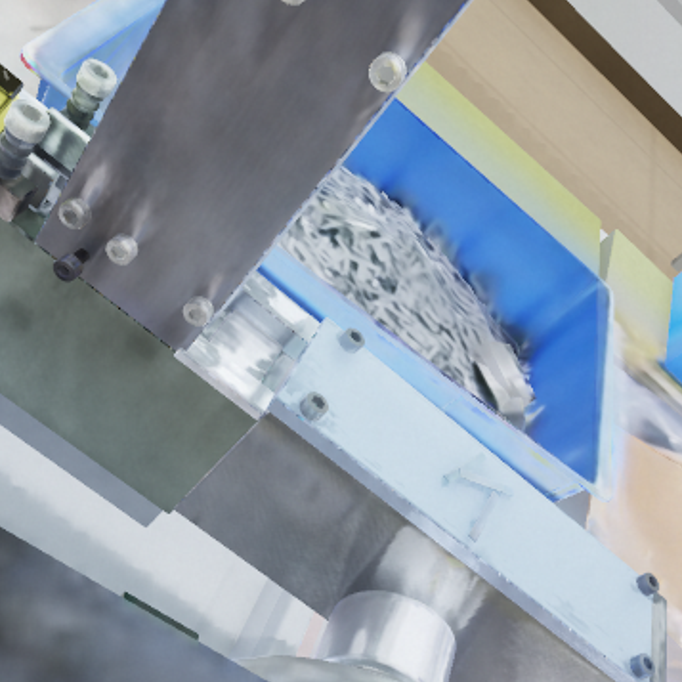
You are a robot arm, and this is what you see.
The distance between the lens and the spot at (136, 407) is 26 cm.
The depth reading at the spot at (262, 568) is 28 cm.
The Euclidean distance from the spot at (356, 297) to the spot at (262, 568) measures 26 cm.
